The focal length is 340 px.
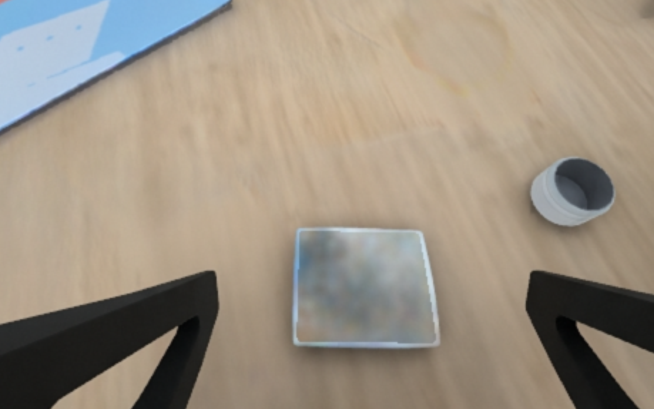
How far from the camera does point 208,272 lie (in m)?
0.10

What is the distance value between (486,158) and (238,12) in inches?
7.99

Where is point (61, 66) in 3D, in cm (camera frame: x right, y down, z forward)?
(-17.4, -9.2, 22.6)

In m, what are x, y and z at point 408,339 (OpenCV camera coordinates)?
(0.034, 0.055, 0.146)

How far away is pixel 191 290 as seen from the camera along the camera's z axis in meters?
0.09

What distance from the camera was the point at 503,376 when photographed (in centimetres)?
16.1

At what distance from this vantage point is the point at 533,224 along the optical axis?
7.23 inches

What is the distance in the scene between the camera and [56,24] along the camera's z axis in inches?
9.41

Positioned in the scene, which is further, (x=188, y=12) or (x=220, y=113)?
(x=188, y=12)

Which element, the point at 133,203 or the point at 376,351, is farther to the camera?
the point at 133,203

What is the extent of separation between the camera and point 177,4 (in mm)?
241

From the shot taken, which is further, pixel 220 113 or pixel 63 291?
pixel 220 113

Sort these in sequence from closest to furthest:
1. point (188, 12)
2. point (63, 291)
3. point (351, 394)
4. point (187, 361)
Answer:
point (187, 361), point (351, 394), point (63, 291), point (188, 12)

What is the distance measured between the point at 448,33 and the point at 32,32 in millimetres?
292

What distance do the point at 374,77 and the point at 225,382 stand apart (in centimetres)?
19.0

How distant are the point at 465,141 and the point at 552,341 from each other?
5.16 inches

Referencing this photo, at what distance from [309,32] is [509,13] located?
0.15 meters

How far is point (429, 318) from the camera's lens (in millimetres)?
149

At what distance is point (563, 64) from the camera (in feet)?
0.72

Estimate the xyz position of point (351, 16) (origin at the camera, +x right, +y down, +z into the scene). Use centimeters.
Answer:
(1.8, -13.9, 24.0)

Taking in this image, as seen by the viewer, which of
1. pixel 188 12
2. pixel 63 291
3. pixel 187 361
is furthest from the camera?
pixel 188 12

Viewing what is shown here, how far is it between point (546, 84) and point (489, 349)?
0.17 meters

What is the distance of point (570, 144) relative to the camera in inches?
7.82
